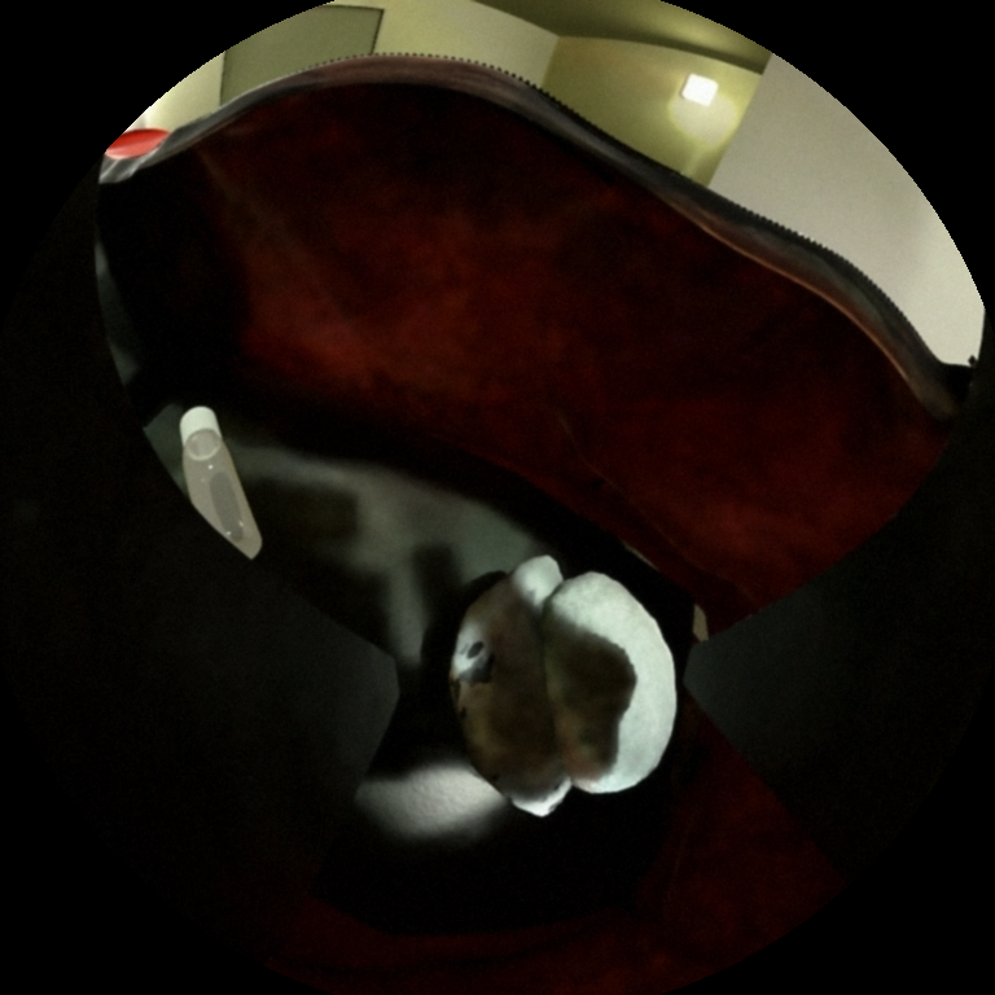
| in-plane offset from the tool axis to the spot at (652, 869) (mm; positive means right and down) | 69, 155 |
| horizontal and vertical fingertip correction for the spot at (755, 529) (mm; use signs: + is right and down) | 93, -24 |
| the spot at (755, 529) forward separation from the gripper tips along the tool axis (mm) | 47 |
| end effector move to the spot at (359, 368) (L/R, U/D, F/B) (mm; count right and down and forward as positive) | -99, -106, 141 |
